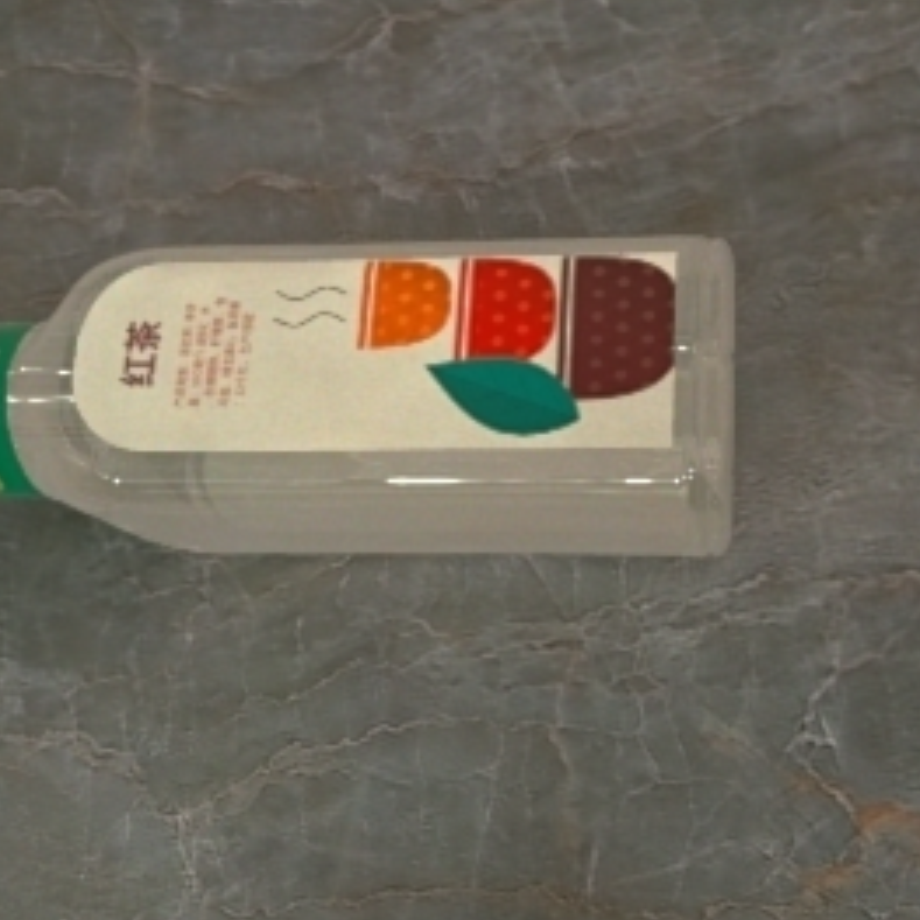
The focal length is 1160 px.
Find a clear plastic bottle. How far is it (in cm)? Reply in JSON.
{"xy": [617, 358], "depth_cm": 20.9}
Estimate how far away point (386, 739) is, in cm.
26.1
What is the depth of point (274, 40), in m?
0.313
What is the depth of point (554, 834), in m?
0.250
